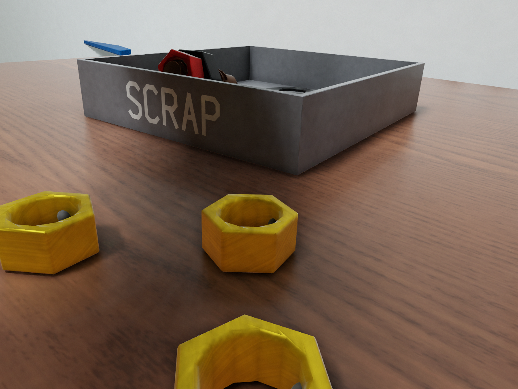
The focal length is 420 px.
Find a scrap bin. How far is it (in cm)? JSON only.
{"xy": [184, 105], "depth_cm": 25.5}
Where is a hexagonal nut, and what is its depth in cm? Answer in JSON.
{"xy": [44, 227], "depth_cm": 13.1}
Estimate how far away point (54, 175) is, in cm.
21.4
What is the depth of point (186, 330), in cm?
11.6
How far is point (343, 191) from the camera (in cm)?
20.7
